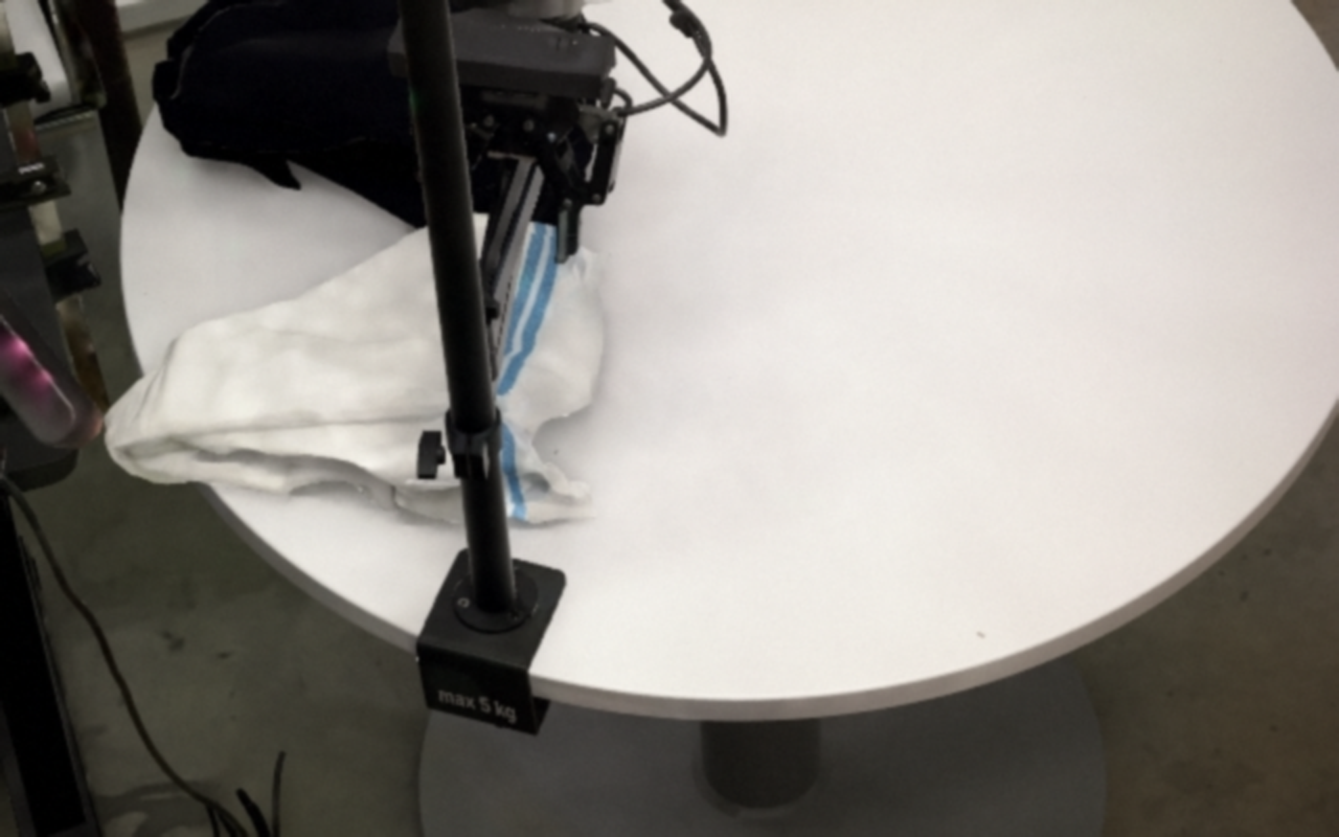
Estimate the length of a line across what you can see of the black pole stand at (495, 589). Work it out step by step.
True span ≈ 7.9 cm
Opposite edges: (445, 576), (558, 605)
Apparent span = √((558 − 445)² + (605 − 576)²) = 117 px
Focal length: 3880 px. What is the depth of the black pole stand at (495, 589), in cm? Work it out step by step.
Depth = focal length × true span / apparent span = 3880 × 7.9 / 117 = 262.0 cm
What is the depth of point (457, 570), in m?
2.554
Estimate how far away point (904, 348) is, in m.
2.676
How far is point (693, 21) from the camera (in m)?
2.299
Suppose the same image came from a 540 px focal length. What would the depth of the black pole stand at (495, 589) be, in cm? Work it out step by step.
Depth = focal length × true span / apparent span = 540 × 7.9 / 117 = 36.5 cm
